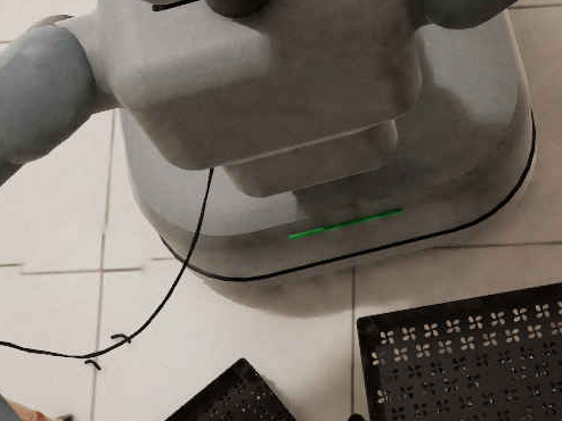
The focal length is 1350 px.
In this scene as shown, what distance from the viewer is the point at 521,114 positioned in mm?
1835

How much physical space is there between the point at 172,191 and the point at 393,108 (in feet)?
1.708

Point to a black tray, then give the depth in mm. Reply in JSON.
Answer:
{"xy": [241, 372], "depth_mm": 1973}

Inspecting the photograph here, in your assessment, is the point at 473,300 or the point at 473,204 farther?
the point at 473,204

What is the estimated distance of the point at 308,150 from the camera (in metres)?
1.529

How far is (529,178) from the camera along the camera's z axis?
1.970m

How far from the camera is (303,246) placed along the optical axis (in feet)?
6.199

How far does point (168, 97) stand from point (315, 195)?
0.531 metres

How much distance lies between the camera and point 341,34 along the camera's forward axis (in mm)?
1291

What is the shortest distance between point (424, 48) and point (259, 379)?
0.540m

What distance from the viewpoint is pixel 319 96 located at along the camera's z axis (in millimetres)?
1367

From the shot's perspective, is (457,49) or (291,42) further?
(457,49)

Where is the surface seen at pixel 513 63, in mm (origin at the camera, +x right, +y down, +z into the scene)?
(318, -202, 1842)

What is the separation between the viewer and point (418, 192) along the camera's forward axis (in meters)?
1.812

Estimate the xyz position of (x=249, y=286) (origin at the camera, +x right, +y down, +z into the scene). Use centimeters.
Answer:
(-4.7, 11.2, 199.6)

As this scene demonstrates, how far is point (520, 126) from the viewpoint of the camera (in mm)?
1834

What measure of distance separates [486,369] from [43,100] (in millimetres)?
660

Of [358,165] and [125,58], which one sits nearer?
[125,58]
